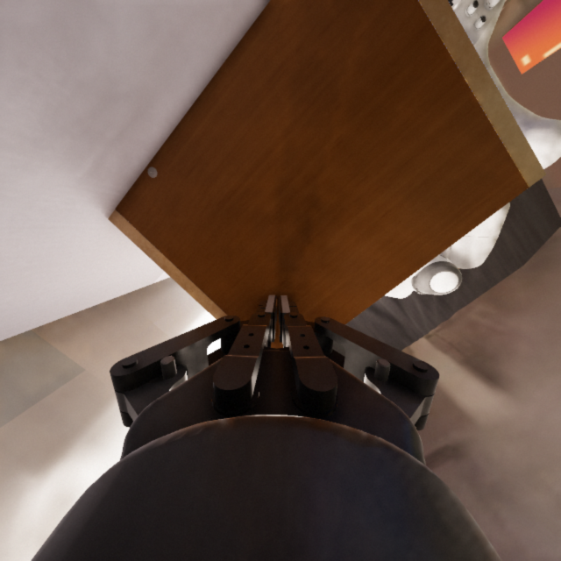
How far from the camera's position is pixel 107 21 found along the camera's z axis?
0.076 m

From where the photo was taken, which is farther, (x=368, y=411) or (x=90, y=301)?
(x=90, y=301)

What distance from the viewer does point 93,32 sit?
75mm

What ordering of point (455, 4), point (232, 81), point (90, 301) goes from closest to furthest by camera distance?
point (232, 81)
point (90, 301)
point (455, 4)

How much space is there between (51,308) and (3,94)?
0.205 meters

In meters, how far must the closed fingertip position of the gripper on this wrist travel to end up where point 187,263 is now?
0.087

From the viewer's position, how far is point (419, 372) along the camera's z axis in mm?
71

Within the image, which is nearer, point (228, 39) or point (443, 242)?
point (228, 39)

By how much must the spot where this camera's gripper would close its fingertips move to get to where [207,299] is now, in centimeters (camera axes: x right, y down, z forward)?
(-6.4, -0.7, 1.5)

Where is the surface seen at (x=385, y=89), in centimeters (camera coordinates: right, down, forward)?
(6.9, -12.5, 12.4)

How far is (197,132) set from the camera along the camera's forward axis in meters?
0.136

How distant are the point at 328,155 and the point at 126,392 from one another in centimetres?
17.2

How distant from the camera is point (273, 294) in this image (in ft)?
0.542

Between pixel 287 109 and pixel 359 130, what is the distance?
0.171 ft

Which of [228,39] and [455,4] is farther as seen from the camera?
[455,4]

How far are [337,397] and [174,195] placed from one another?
0.555ft

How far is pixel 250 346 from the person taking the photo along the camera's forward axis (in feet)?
0.252

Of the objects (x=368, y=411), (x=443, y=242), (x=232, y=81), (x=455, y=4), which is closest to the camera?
(x=368, y=411)

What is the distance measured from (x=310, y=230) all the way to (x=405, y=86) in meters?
0.107

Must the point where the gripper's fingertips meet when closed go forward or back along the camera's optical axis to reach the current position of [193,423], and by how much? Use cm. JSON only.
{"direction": "back", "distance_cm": 10.3}

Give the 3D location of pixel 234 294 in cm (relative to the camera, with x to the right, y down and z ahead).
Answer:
(-4.1, 1.3, 16.7)

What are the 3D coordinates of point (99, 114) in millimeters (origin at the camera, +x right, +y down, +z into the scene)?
(-93, -86, 97)

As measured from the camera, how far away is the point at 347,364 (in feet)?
0.309

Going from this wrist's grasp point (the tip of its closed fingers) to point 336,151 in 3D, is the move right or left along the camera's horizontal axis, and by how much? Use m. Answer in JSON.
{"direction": "right", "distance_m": 0.042}

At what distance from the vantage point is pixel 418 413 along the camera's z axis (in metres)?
0.069

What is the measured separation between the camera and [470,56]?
11.8 centimetres

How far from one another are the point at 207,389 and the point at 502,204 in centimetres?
22.2
